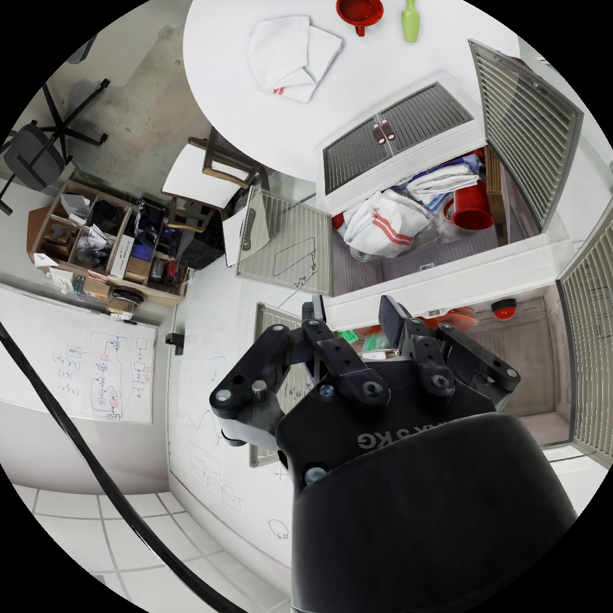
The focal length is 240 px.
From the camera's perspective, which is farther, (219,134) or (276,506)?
(219,134)

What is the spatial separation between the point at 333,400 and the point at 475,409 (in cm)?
5.5

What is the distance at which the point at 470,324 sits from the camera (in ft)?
1.323

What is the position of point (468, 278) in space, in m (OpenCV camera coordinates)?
(0.220, -0.039, 0.269)

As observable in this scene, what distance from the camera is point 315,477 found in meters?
0.051

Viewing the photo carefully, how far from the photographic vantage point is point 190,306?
5.806ft

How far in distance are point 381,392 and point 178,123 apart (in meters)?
1.746

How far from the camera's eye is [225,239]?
1.374 m

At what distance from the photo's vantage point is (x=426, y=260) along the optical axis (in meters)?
0.611

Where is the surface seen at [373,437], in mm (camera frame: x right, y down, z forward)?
(20, 39, 61)

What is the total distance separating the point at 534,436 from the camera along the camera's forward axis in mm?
208

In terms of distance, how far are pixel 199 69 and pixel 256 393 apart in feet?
2.388

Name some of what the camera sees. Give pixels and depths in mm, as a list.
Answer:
- brown wooden block (493,164): 253 mm
- white folded cloth (436,181): 357 mm
- toy red buzzer (503,312): 376 mm
- white towel (376,232): 485 mm

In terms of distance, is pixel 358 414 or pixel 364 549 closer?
pixel 364 549

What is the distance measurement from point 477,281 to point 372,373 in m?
0.281

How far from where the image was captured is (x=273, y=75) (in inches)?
14.70

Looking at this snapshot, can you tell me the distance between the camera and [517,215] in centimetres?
39.5

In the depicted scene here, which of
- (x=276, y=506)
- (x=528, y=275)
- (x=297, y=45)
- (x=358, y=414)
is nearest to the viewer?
(x=358, y=414)
